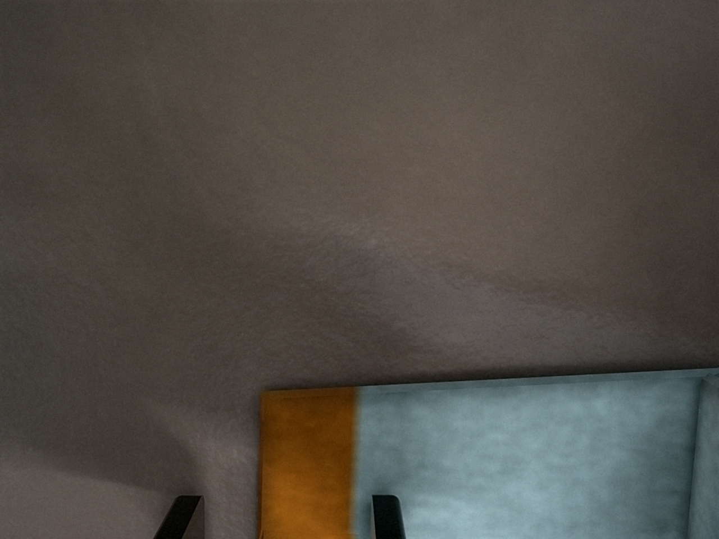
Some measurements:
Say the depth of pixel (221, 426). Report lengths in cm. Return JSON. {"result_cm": 16.4}
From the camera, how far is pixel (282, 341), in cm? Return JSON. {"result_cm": 16.2}
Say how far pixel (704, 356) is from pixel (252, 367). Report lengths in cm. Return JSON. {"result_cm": 10.6}
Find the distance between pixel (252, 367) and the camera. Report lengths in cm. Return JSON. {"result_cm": 16.2}
